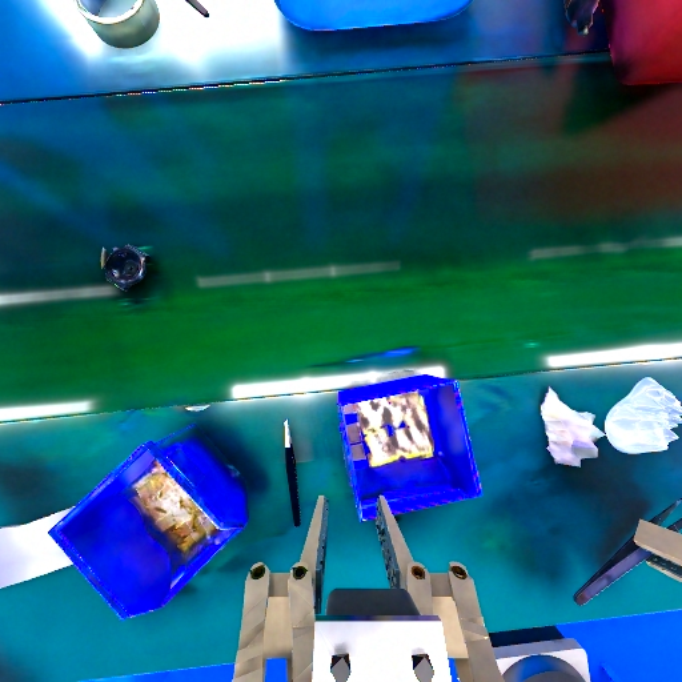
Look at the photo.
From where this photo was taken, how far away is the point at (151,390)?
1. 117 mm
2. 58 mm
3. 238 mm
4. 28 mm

3

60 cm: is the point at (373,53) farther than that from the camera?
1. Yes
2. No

2

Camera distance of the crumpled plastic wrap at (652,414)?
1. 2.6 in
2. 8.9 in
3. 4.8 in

2

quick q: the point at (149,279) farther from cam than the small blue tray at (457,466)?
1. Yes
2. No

1

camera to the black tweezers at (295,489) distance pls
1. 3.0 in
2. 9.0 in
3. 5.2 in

2

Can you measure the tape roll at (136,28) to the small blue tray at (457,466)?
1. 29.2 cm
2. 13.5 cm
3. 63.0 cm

3

